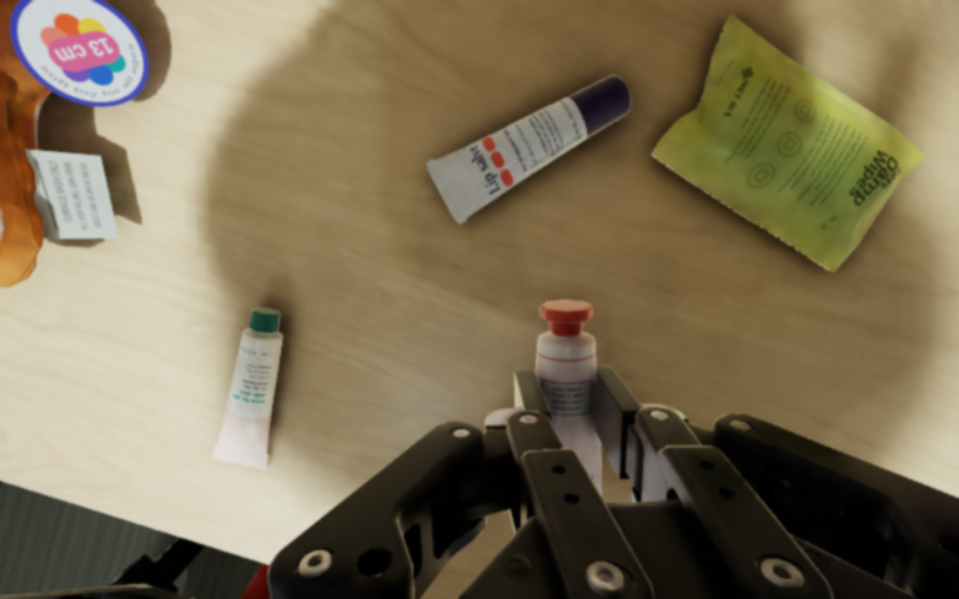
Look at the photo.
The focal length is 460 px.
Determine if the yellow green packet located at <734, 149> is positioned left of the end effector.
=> no
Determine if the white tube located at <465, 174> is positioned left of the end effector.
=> yes
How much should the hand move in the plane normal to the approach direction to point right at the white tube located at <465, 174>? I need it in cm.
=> left 3.6; up 7.9
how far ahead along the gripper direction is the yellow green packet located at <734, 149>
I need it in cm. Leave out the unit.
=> 3.1
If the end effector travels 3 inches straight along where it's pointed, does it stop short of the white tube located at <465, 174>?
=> no
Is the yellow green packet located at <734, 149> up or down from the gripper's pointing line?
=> up
